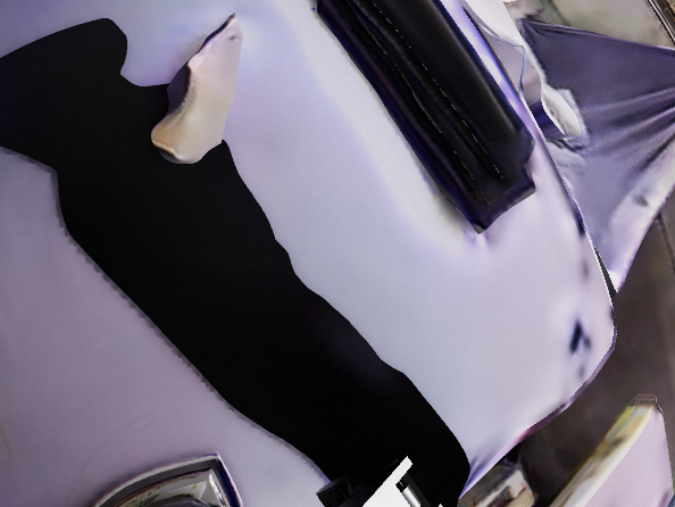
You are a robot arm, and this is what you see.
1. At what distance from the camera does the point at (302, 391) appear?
0.354m
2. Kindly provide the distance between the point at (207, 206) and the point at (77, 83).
0.167m
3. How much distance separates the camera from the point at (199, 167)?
0.360m
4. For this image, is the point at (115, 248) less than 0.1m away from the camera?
no
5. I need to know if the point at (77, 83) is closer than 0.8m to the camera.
yes
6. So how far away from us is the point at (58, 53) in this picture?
0.330m
